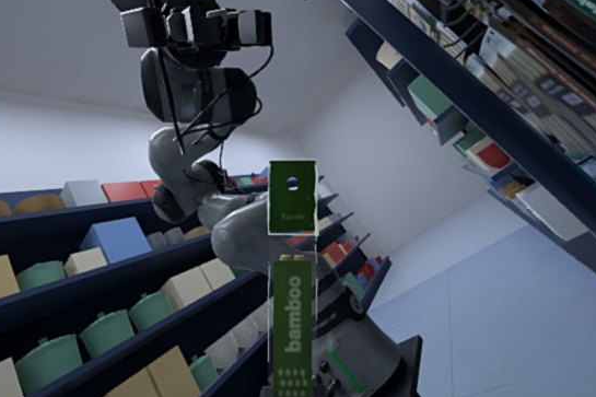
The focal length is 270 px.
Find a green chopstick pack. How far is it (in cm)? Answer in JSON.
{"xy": [295, 389], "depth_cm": 13.0}
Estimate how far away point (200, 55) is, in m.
0.300
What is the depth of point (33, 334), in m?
1.182
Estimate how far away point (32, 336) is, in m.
1.176
